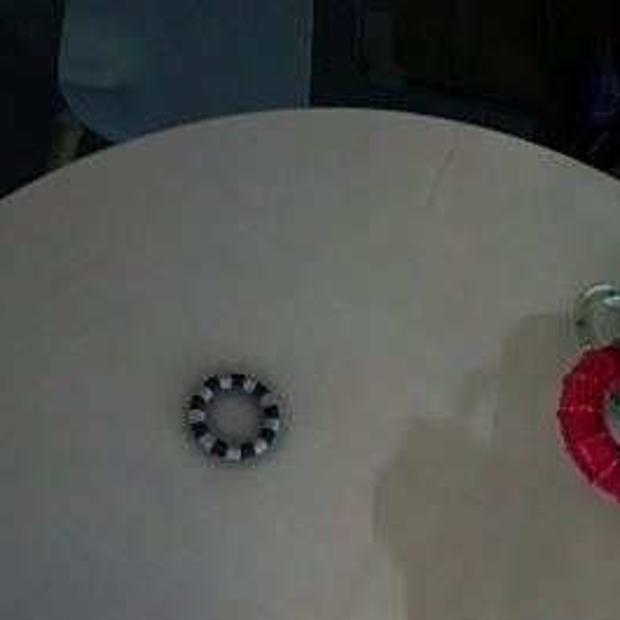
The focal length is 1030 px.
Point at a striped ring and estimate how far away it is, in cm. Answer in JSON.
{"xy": [270, 417], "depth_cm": 69.7}
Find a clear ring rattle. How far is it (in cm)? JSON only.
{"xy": [583, 338], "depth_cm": 79.1}
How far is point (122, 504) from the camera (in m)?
0.657
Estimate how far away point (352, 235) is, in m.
0.774
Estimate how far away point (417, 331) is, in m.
0.767
